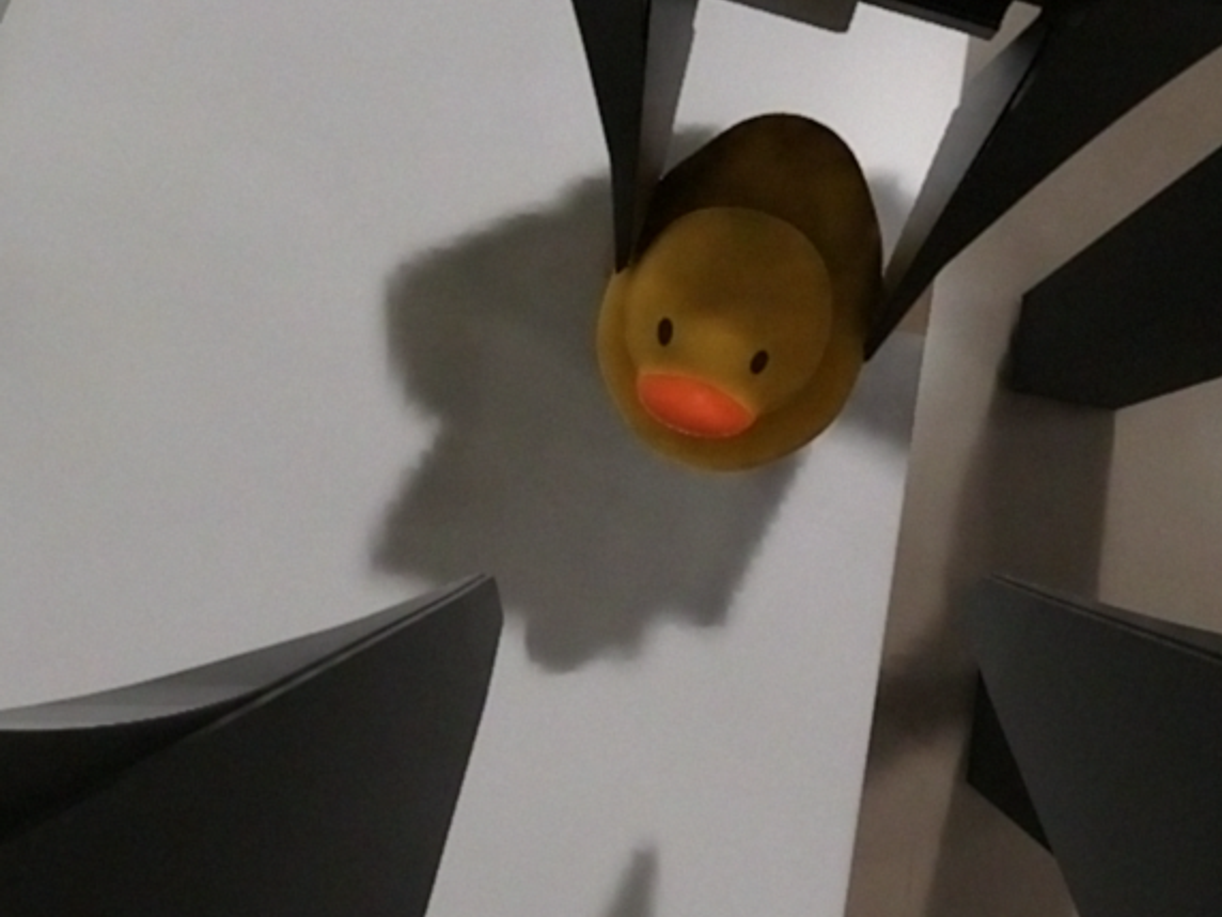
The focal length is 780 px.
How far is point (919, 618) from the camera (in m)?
1.002
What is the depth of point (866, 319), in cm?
20.2
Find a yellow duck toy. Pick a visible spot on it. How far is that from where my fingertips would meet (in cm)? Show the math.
Where the fingertips would meet: pixel (735, 595), depth ≈ 12.3 cm
Yellow duck toy: pixel (701, 293), depth ≈ 15.6 cm
Forward = object depth - fingertip depth = 15.6 - 12.3 = 3.3 cm
Right of the fingertips ≈ -0.5 cm
Down from the fingertips ≈ -5.1 cm
Distance = sqrt(forward^2 + right^2 + down^2) = sqrt(3.3^2 + (-0.5)^2 + (-5.1)^2) = 6.1 cm
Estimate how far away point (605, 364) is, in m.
0.205
